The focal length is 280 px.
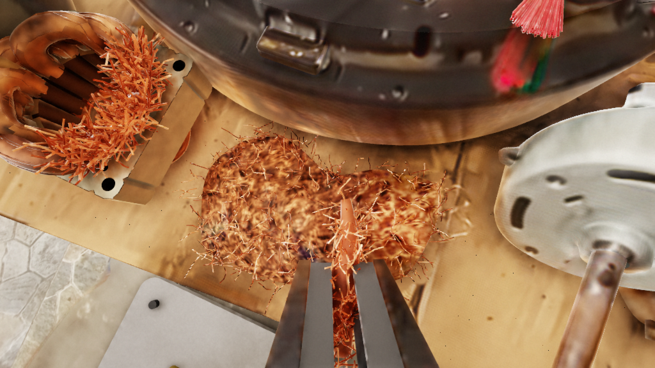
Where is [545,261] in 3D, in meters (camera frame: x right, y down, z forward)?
(0.105, 0.037, 0.133)

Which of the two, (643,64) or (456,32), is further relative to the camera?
(643,64)

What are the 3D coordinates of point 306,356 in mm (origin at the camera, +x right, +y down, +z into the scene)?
(-5, 39, 63)

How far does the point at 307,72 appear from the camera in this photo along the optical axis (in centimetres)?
10.8

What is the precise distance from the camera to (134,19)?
18.3 centimetres

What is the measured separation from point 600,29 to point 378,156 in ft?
0.333

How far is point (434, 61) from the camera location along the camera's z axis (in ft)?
0.340

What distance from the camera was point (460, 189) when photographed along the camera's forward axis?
15.7 cm

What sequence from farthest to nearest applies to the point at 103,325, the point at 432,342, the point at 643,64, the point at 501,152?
the point at 103,325
the point at 643,64
the point at 432,342
the point at 501,152

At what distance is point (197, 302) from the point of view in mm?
541

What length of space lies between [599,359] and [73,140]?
261 millimetres

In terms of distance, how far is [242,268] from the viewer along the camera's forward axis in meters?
0.151

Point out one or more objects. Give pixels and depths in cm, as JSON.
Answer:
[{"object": "copper wound motor stator", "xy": [91, 65], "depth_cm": 14.5}]

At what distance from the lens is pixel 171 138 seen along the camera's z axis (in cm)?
14.0

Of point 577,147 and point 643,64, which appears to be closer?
point 577,147

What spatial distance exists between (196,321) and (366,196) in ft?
1.777

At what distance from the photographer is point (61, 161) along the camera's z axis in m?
0.113

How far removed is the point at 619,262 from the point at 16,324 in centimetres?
103.0
